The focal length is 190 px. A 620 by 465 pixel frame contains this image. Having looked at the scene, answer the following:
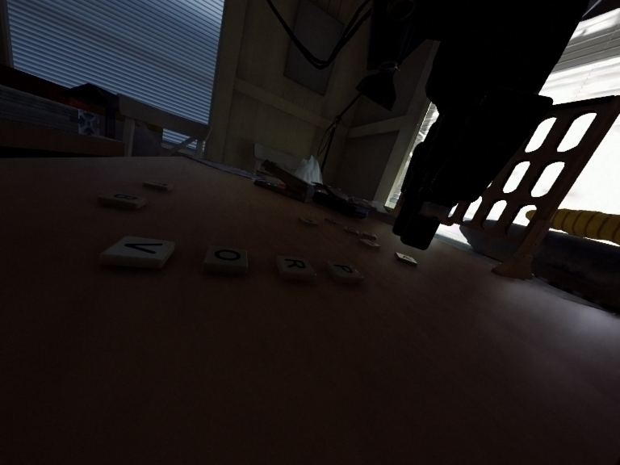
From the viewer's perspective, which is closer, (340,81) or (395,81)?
(395,81)

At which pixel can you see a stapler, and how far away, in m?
(304, 194), 0.385 m

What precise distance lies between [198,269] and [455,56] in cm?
20.7

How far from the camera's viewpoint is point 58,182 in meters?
0.127

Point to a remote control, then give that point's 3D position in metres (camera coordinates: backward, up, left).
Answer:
[353,209], at (-0.354, 0.043, -0.082)

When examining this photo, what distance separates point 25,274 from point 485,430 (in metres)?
0.139

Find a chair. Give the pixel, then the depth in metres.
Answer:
[140, 110], 1.012 metres

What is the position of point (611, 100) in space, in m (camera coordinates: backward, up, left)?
(-0.230, 0.159, -0.364)

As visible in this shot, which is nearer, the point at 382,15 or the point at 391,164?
the point at 382,15

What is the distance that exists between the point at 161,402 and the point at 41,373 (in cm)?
2.4

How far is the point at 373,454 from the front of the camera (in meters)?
0.040

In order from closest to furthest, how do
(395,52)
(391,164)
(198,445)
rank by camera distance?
(198,445), (395,52), (391,164)

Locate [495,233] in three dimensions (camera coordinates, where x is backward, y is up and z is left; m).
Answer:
(-0.308, -0.002, -0.299)

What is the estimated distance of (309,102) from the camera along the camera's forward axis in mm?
1432

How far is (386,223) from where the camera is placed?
46.8 centimetres

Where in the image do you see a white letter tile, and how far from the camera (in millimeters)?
(133, 257), 71 millimeters

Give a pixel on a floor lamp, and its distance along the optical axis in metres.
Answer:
(370, 88), 0.835 metres

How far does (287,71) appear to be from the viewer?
130.9cm

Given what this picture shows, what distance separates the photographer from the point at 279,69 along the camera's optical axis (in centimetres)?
129.9

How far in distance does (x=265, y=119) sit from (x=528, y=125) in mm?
1550

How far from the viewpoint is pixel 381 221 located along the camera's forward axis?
474 mm

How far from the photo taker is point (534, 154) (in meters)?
0.283
